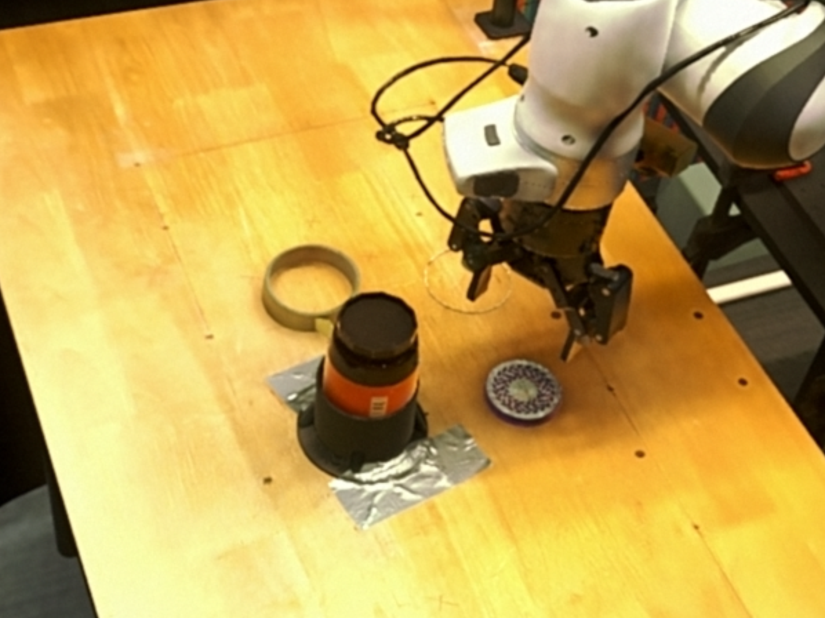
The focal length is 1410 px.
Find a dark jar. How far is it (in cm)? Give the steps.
Location: (381, 341)
Endpoints: (365, 416), (381, 291)
Span in pixels = √((381 − 365)² + (416 − 291)²) = 126 px
Physical span ≈ 9.5 cm
Depth = focal length × physical span ÷ span in pixels = 1410 × 9.5 ÷ 126 = 106.3 cm
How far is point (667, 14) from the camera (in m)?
0.873
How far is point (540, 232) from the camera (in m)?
0.991
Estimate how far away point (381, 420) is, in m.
1.067
